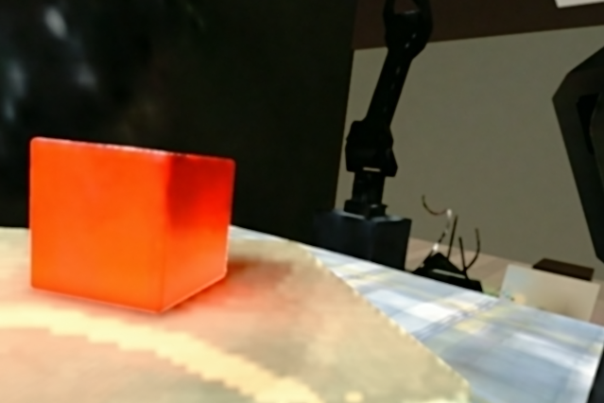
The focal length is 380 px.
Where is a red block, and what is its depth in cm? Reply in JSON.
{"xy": [103, 247], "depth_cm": 7.4}
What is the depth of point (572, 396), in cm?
15.7
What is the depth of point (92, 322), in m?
0.068
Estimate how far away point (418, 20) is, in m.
0.716
